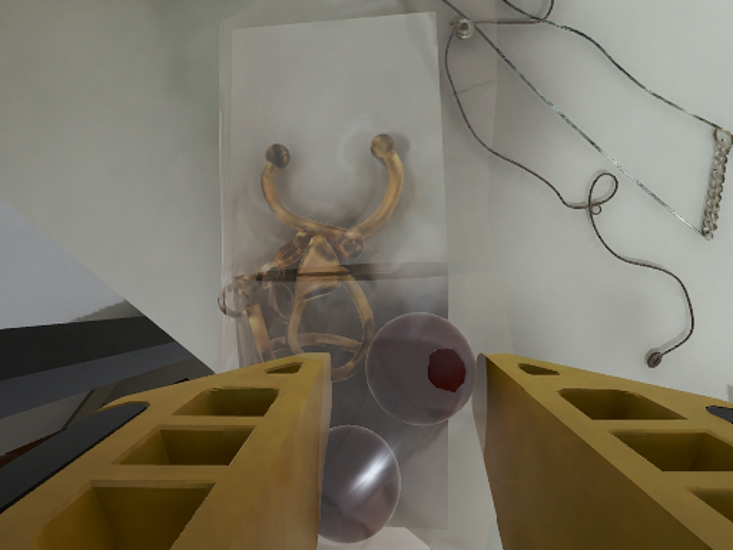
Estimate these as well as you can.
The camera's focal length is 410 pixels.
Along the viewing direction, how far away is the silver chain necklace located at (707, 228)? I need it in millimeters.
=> 146mm
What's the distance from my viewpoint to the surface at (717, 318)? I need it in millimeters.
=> 146mm
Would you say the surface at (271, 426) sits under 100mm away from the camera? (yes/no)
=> yes
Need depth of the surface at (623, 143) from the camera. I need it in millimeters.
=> 151mm
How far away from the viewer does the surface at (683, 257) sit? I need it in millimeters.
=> 148mm
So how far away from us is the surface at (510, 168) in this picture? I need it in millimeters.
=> 153mm
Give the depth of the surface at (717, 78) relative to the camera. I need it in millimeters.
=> 150mm
